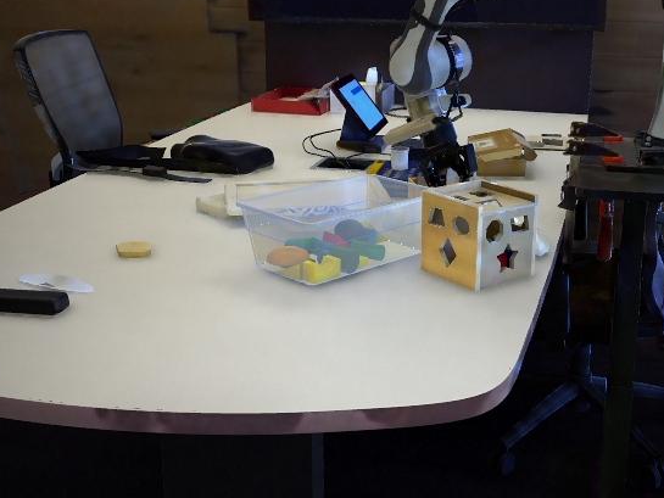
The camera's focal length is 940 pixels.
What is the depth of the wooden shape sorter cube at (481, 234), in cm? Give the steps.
True span ≈ 19.4 cm
Opposite edges: (421, 233), (536, 236)
Span in pixels = √((536 − 421)² + (236 − 233)²) = 115 px
Distance = focal length × true span ÷ span in pixels = 940 × 19.4 ÷ 115 = 158.6 cm
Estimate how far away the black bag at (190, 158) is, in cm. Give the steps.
True span ≈ 47.6 cm
Opposite edges: (80, 158), (274, 158)
Span in pixels = 274 − 80 = 194 px
Distance = focal length × true span ÷ span in pixels = 940 × 47.6 ÷ 194 = 230.6 cm
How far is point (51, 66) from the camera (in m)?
2.759
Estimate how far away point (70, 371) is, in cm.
121.1
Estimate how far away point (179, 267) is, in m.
1.617
